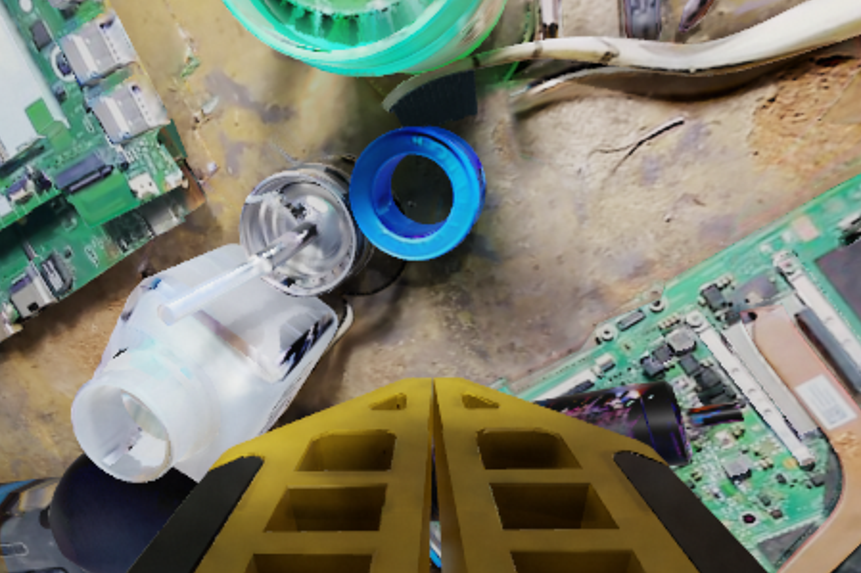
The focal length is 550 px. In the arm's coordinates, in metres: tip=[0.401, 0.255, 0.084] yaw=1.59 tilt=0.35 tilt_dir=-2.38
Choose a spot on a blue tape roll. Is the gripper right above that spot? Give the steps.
Blue tape roll: pixel (457, 165)
Spot straight below the gripper: (493, 263)
Offset right in the picture ≈ -0.009 m
Offset up in the picture ≈ 0.034 m
Picture right, in the arm's axes = (cos(yaw), sin(yaw)) = (cos(1.59), sin(1.59)) = (-0.019, 1.000)
Picture up, in the arm's axes = (-sin(yaw), cos(yaw)) = (-1.000, -0.019)
Move = offset right × picture right + offset up × picture up = -0.009 × (-0.019, 1.000) + 0.034 × (-1.000, -0.019) = (-0.034, -0.010) m
New position = tip + move = (0.401, 0.255) + (-0.034, -0.010) = (0.367, 0.245) m
Distance to move = √((-0.034)² + (-0.010)²) = 0.035 m
Lined up (within 0.02 m)? 0.035 ≥ 0.02, so no
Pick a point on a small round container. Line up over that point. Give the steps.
Small round container: pixel (313, 230)
Spot straight below the gripper: (493, 263)
Offset right in the picture ≈ -0.058 m
Offset up in the picture ≈ 0.012 m
Picture right, in the arm's axes = (cos(yaw), sin(yaw)) = (cos(1.59), sin(1.59)) = (-0.019, 1.000)
Picture up, in the arm's axes = (-sin(yaw), cos(yaw)) = (-1.000, -0.019)
Move = offset right × picture right + offset up × picture up = -0.058 × (-0.019, 1.000) + 0.012 × (-1.000, -0.019) = (-0.011, -0.058) m
New position = tip + move = (0.401, 0.255) + (-0.011, -0.058) = (0.390, 0.197) m
Distance to move = √((-0.011)² + (-0.058)²) = 0.059 m
Lined up before the move (within 0.02 m)? 0.059 ≥ 0.02, so no
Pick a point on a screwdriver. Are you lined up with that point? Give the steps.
Screwdriver: pixel (647, 8)
Spot straight below the gripper: (493, 263)
Offset right in the picture ≈ 0.039 m
Offset up in the picture ≈ 0.075 m
Picture right, in the arm's axes = (cos(yaw), sin(yaw)) = (cos(1.59), sin(1.59)) = (-0.019, 1.000)
Picture up, in the arm's axes = (-sin(yaw), cos(yaw)) = (-1.000, -0.019)
Move = offset right × picture right + offset up × picture up = 0.039 × (-0.019, 1.000) + 0.075 × (-1.000, -0.019) = (-0.076, 0.038) m
New position = tip + move = (0.401, 0.255) + (-0.076, 0.038) = (0.325, 0.293) m
Distance to move = √((-0.076)² + 0.038²) = 0.085 m
Lined up (within 0.02 m)? 0.085 ≥ 0.02, so no
